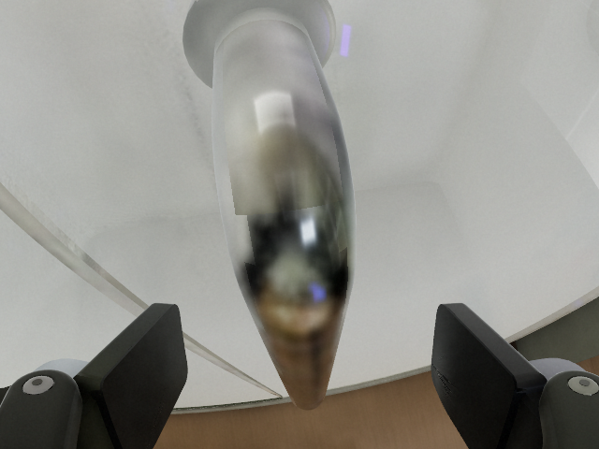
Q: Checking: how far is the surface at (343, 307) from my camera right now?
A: 2.3 inches.
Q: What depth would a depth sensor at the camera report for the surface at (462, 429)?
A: 2.2 inches.
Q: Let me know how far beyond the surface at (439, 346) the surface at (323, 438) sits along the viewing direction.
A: 34.7 inches.
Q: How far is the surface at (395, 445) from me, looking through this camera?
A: 36.5 inches.
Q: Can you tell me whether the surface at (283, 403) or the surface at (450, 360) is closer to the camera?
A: The surface at (450, 360).
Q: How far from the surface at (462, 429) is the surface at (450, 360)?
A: 0.6 inches.
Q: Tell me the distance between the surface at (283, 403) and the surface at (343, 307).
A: 44.1 inches.
